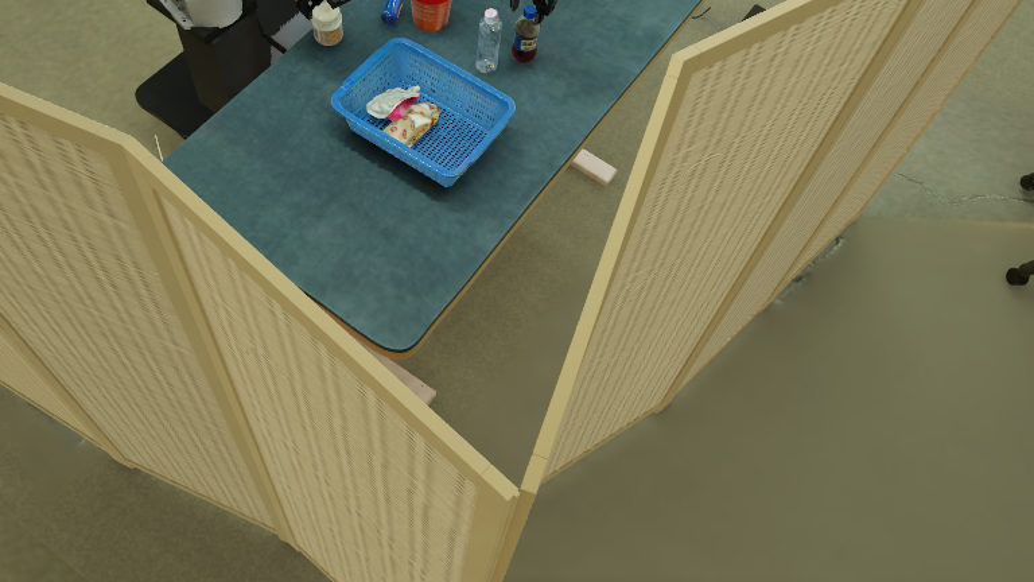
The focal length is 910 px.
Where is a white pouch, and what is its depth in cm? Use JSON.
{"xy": [380, 108], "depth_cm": 209.7}
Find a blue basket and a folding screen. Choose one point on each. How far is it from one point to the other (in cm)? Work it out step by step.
Blue basket: pixel (404, 50), depth ≈ 213.5 cm
Folding screen: pixel (89, 257), depth ≈ 123.2 cm
Gap in the image plane ≈ 60.5 cm
Depth gap = 213.5 - 123.2 = 90.3 cm
Straight-line distance = √(gap in the image plane² + depth gap²) = √(60.5² + 90.3²) = 108.7 cm
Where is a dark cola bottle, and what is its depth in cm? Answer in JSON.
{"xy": [525, 46], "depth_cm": 220.7}
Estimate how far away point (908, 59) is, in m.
1.663
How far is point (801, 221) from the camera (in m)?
2.123
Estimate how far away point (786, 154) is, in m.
1.533
